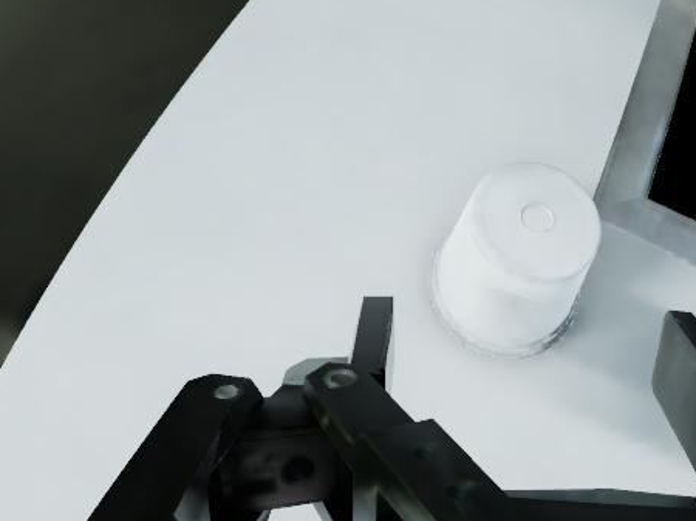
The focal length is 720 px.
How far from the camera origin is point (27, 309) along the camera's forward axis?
1.16 m

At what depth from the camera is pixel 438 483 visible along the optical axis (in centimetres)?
8.5

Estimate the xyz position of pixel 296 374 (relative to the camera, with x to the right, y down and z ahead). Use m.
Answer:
(-0.010, 0.021, 0.132)

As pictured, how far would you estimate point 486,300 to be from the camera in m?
0.20

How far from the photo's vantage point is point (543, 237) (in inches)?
7.21

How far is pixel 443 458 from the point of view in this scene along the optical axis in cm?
9.1

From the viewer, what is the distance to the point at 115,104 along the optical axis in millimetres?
1332

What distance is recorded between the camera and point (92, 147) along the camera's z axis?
129.1 cm

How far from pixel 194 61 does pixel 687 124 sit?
3.315 feet

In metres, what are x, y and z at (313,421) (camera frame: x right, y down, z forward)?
(-0.006, 0.026, 0.115)

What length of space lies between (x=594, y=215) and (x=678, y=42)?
0.449 feet

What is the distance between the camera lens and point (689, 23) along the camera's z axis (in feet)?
0.90

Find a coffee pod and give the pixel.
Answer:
[512, 309]
